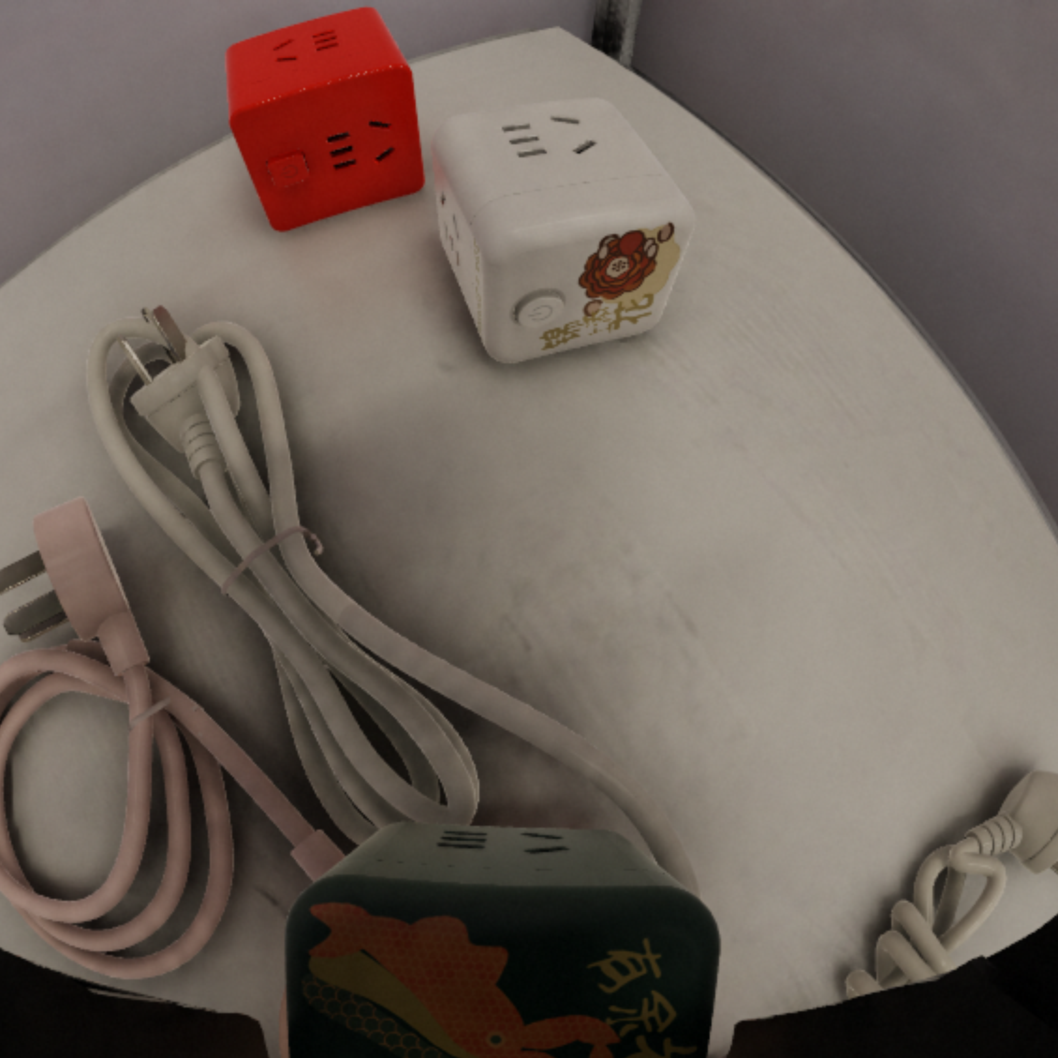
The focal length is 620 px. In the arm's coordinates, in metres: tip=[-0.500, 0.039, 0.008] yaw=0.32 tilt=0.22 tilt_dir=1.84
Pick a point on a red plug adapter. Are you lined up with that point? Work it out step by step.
Red plug adapter: at (354, 81)
Where the gripper would land: (499, 958)
Gap right in the picture ≈ -0.044 m
Gap up in the picture ≈ 0.235 m
Picture right, in the arm's axes = (cos(yaw), sin(yaw)) = (cos(0.32), sin(0.32)) = (0.949, 0.315)
Picture up, in the arm's axes = (-sin(yaw), cos(yaw)) = (-0.315, 0.949)
Move = gap right * picture right + gap up * picture up = -0.044 * (0.949, 0.315) + 0.235 * (-0.315, 0.949) = (-0.116, 0.209) m
Goal = tip + move = (-0.500, 0.039) + (-0.116, 0.209) = (-0.616, 0.248) m
Length of the move = sqrt((-0.116)^2 + 0.209^2) = 0.239 m
Lined up (within 0.02 m)? 0.239 >= 0.02, so no
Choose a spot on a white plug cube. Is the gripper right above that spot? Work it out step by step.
White plug cube: at (553, 242)
Where the gripper would land: (499, 958)
Gap right in the picture ≈ 0.013 m
Gap up in the picture ≈ 0.159 m
Picture right, in the arm's axes = (cos(yaw), sin(yaw)) = (cos(0.32), sin(0.32)) = (0.949, 0.315)
Picture up, in the arm's axes = (-sin(yaw), cos(yaw)) = (-0.315, 0.949)
Move = gap right * picture right + gap up * picture up = 0.013 * (0.949, 0.315) + 0.159 * (-0.315, 0.949) = (-0.038, 0.155) m
Goal = tip + move = (-0.500, 0.039) + (-0.038, 0.155) = (-0.538, 0.194) m
Length of the move = sqrt((-0.038)^2 + 0.155^2) = 0.160 m
Lined up (within 0.02 m)? 0.160 >= 0.02, so no
